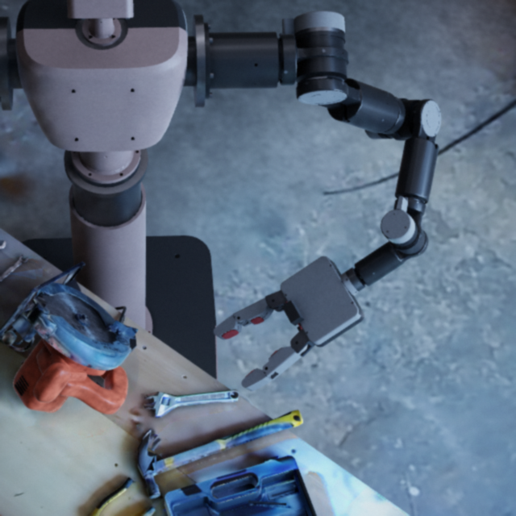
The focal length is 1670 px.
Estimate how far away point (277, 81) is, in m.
2.99
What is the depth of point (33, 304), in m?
3.16
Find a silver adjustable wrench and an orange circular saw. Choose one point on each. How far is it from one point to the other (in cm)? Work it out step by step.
Silver adjustable wrench: pixel (164, 402), depth ≈ 325.4 cm
Orange circular saw: pixel (56, 309), depth ≈ 313.6 cm
Gap in the image plane ≈ 27.1 cm
Depth gap = 325.4 - 313.6 = 11.8 cm
Total distance = √(gap in the image plane² + depth gap²) = √(27.1² + 11.8²) = 29.6 cm
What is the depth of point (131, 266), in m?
3.53
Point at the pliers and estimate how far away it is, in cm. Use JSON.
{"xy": [115, 493], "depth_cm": 315.0}
